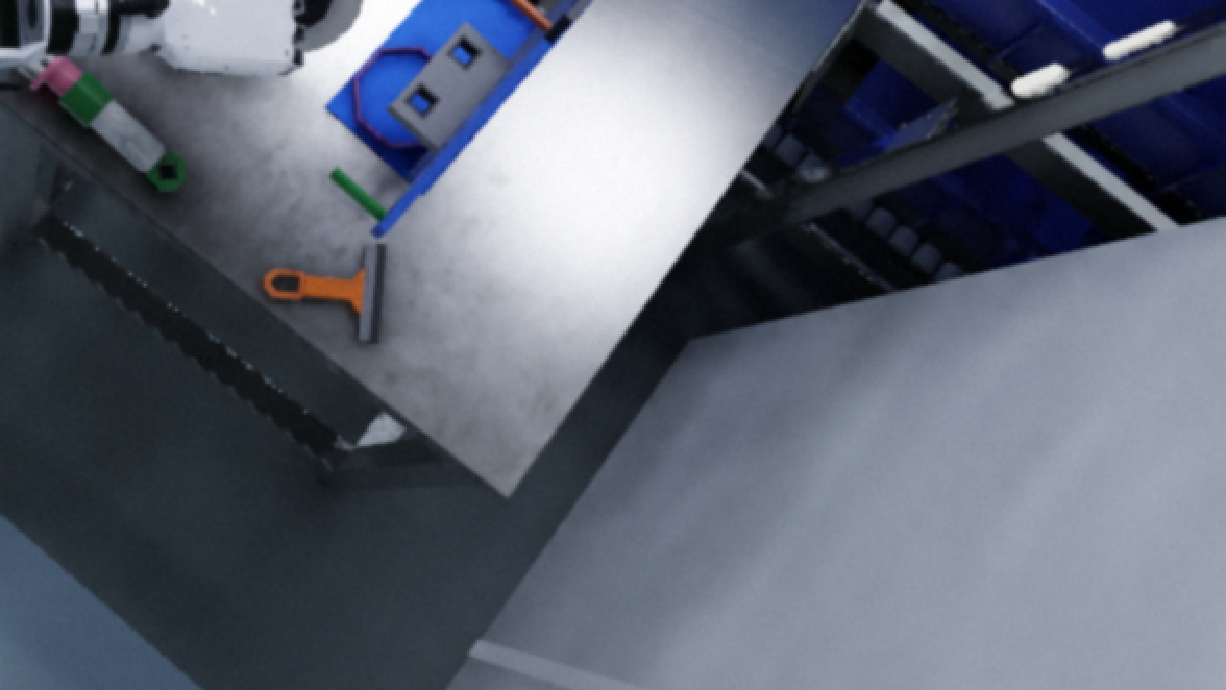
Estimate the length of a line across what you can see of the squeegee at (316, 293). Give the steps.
Actual span ≈ 9.5 cm
Endpoints: (266, 293), (383, 293)
Span in the image = 383 − 266 = 117 px
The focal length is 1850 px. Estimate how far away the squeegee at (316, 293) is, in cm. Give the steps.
Distance = focal length × actual span / span in the image = 1850 × 9.5 / 117 = 150.2 cm
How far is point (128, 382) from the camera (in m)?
2.196
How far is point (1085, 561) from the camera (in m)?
1.167
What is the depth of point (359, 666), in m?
2.203
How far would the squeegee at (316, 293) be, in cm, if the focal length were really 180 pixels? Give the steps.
Distance = focal length × actual span / span in the image = 180 × 9.5 / 117 = 14.6 cm
